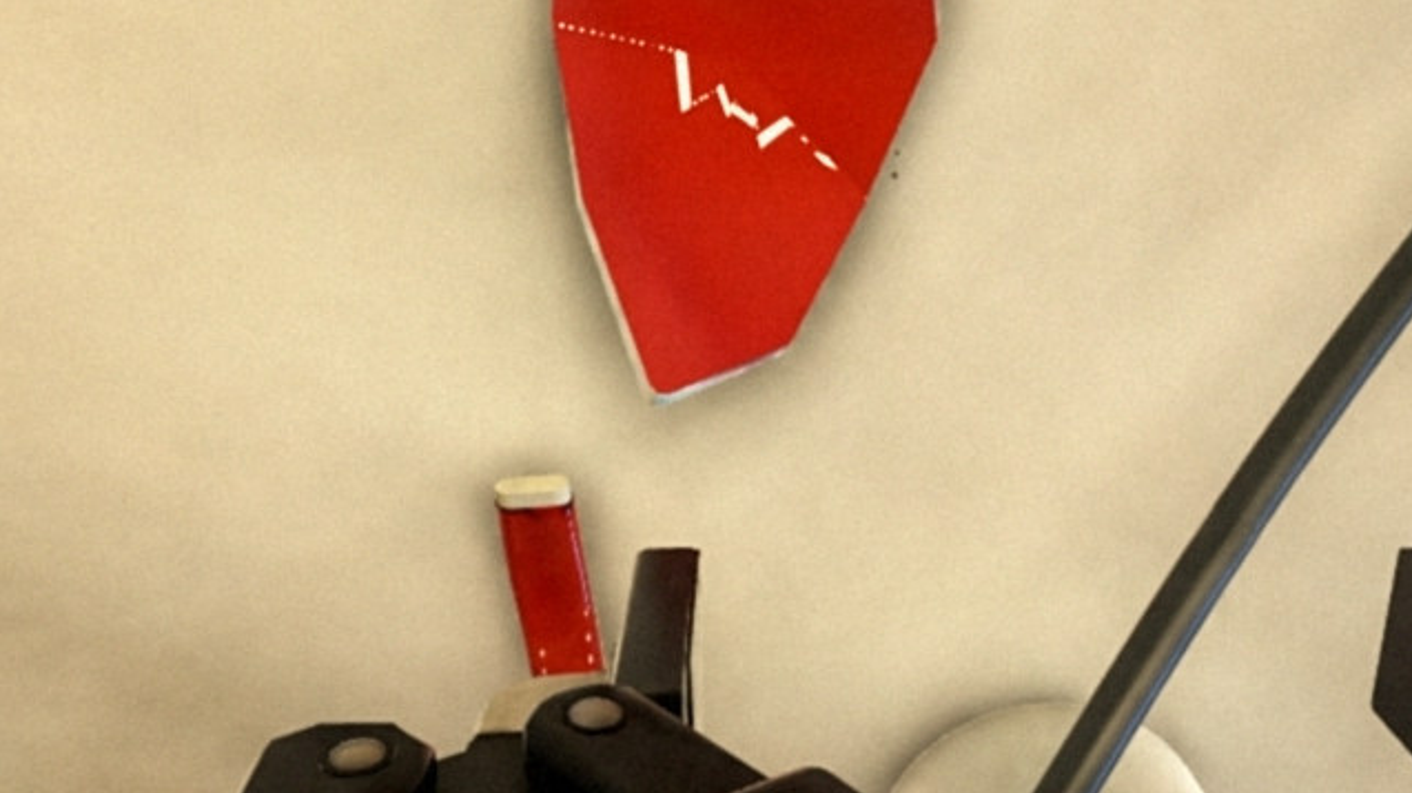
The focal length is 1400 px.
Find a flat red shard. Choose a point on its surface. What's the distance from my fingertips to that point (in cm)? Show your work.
Where the fingertips would meet: at (1017, 591), depth ≈ 17.1 cm
Flat red shard: at (799, 23), depth ≈ 25.2 cm
Forward = object depth - fingertip depth = 25.2 - 17.1 = 8.1 cm
Right of the fingertips ≈ -2.3 cm
Down from the fingertips ≈ -10.1 cm
Straight-line distance = √(forward² + right² + down²) = √(8.1² + (-2.3)² + (-10.1)²) = 13.1 cm
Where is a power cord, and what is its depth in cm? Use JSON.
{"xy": [1082, 778], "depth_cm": 20.6}
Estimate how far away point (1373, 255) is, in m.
0.277
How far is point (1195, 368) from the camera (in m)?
0.285
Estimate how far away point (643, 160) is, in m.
0.252
